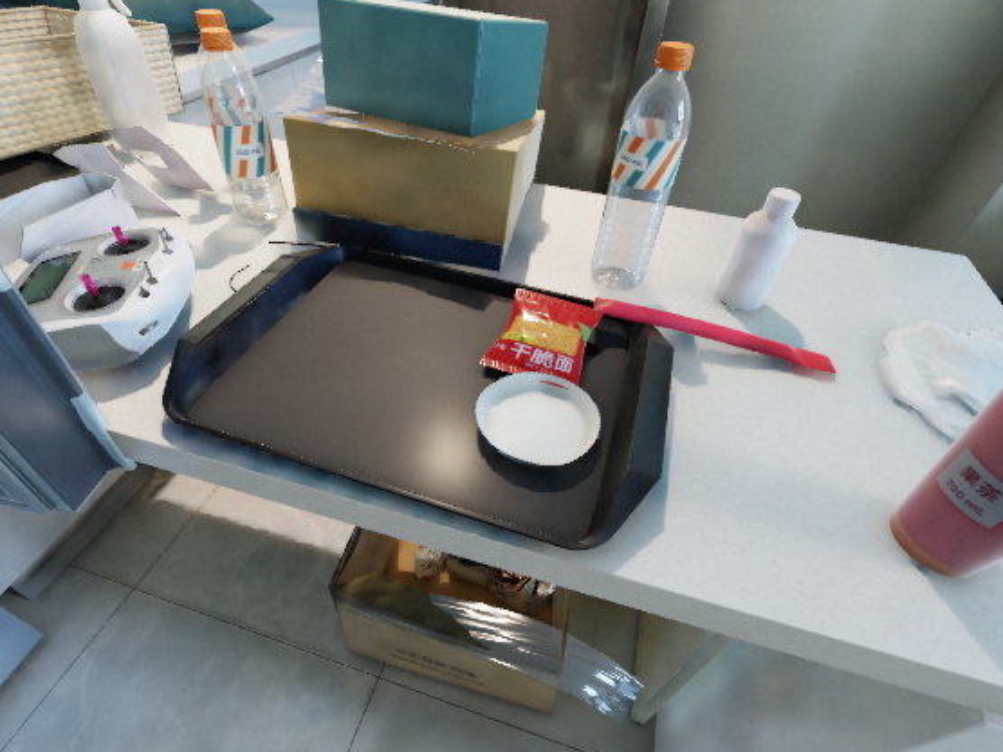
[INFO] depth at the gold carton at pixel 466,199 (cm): 58.3
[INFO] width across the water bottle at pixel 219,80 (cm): 6.3
